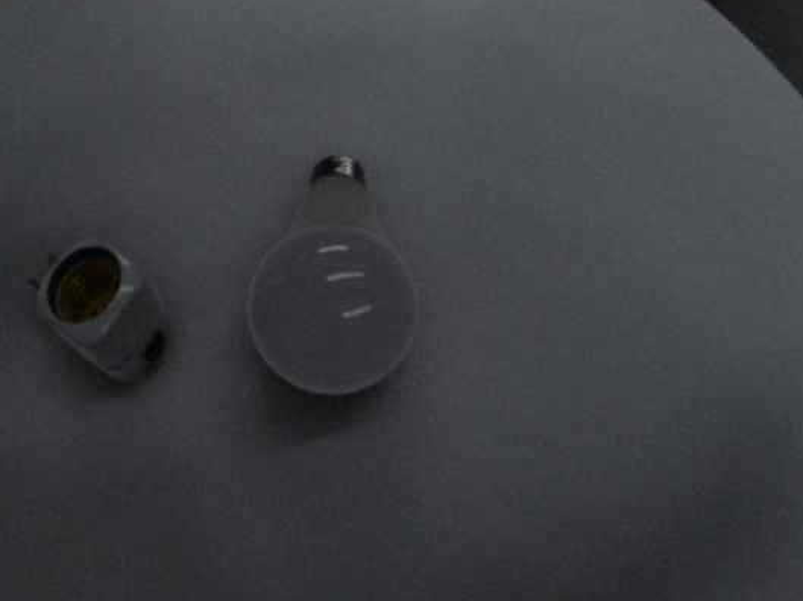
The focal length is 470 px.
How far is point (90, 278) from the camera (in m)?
0.157
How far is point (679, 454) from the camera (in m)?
0.200
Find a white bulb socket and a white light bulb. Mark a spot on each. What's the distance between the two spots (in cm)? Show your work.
White bulb socket: at (78, 299), depth ≈ 15.7 cm
White light bulb: at (358, 293), depth ≈ 13.9 cm
Gap in the image plane ≈ 11.8 cm
Depth gap = 15.7 − 13.9 = 1.8 cm
Distance = √(gap in the image plane² + depth gap²) = √(11.8² + 1.8²) = 11.9 cm
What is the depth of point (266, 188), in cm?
22.2
